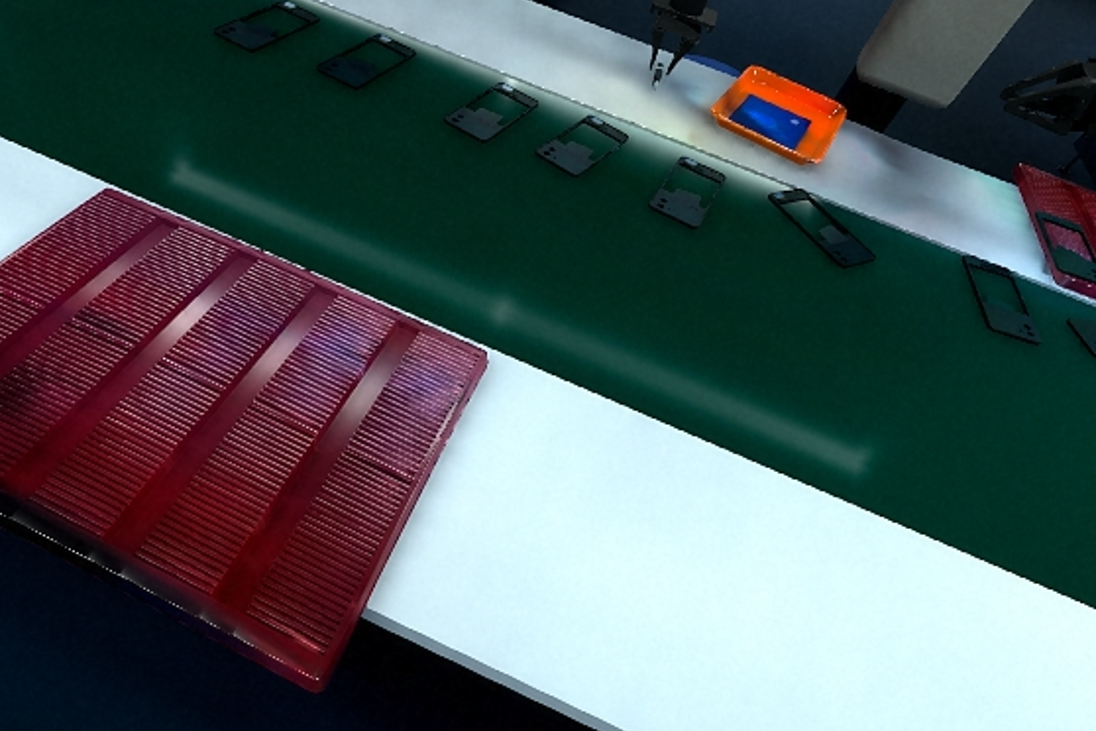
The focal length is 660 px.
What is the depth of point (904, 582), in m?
0.604
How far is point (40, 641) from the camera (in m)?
1.107
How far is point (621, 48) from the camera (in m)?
1.187
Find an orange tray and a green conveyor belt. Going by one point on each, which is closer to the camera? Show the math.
Orange tray: at (796, 95), depth ~ 118.8 cm
Green conveyor belt: at (660, 337), depth ~ 75.0 cm
Depths: 75.0 < 118.8
Closer to the camera: green conveyor belt
